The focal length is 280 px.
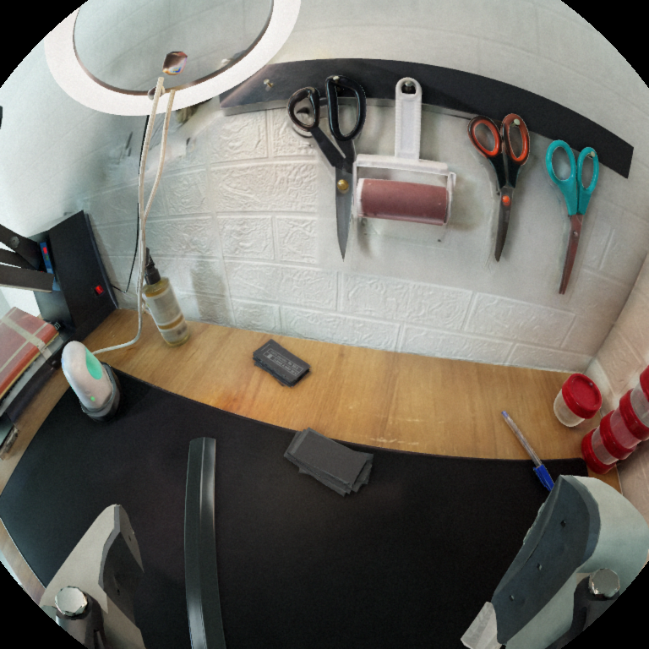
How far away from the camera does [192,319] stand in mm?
529

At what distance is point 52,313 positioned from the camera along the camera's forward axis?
1.547 ft

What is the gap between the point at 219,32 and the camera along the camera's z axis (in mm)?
193

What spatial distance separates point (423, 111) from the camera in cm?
23.1

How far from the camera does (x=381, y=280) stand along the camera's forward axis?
38.2cm

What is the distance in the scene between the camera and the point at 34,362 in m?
0.310

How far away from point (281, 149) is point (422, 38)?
0.738ft

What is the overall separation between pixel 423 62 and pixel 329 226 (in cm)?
24.6

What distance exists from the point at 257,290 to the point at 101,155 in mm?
434

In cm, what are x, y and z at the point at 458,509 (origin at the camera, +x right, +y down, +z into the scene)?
(15.2, 21.0, 24.0)

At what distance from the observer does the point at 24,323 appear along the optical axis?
0.370 m

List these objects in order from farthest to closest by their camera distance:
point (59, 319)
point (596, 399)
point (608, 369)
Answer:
point (59, 319), point (608, 369), point (596, 399)

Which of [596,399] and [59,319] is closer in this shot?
[596,399]

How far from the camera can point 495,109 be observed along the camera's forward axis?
194mm

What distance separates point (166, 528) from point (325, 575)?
7.42 inches

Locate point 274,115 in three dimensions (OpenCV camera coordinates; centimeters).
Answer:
(-6.2, -26.0, 27.2)

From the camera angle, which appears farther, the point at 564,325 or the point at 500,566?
the point at 564,325
